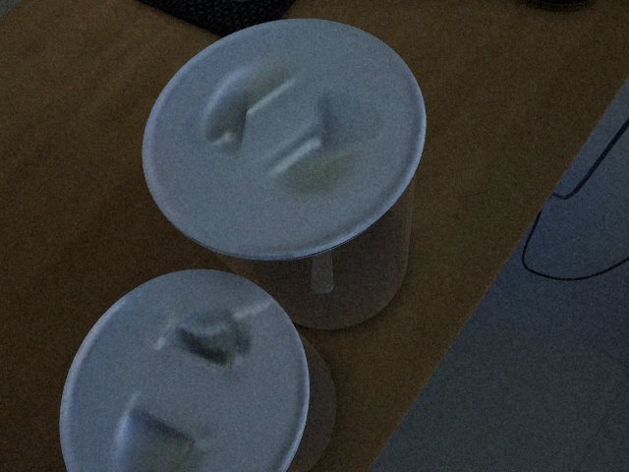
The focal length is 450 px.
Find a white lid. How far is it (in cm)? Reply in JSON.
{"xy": [288, 151], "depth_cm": 18.5}
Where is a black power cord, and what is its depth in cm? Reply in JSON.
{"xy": [608, 147], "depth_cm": 56.3}
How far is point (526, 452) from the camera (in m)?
0.97
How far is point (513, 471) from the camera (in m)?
0.96
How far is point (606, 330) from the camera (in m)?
1.05
